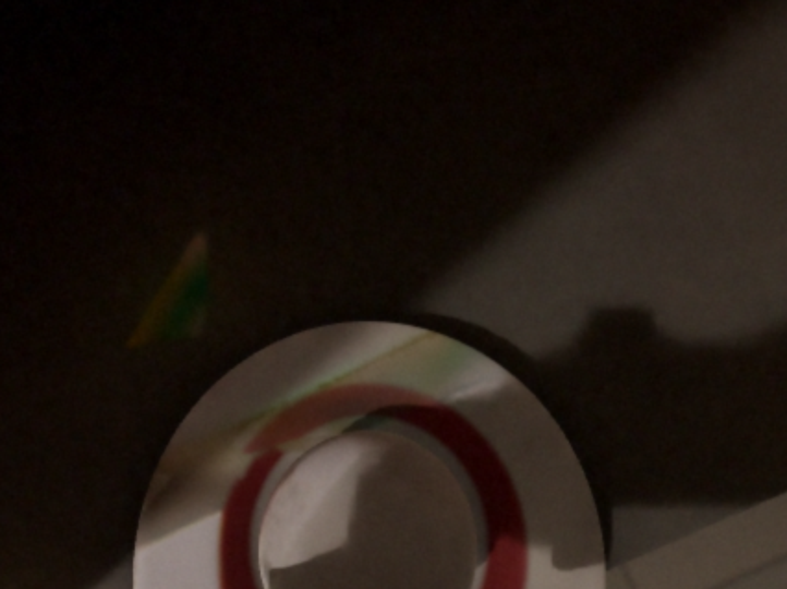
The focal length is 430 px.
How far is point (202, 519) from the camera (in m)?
0.164
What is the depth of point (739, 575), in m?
0.196
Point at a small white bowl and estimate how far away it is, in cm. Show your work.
Location: (364, 503)
Edge pixels: (258, 550), (476, 550)
Apparent span = 476 - 258 = 218 px
Physical span ≈ 6.8 cm
Depth = focal length · physical span / apparent span = 430 · 6.8 / 218 = 13.4 cm
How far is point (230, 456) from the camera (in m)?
0.171
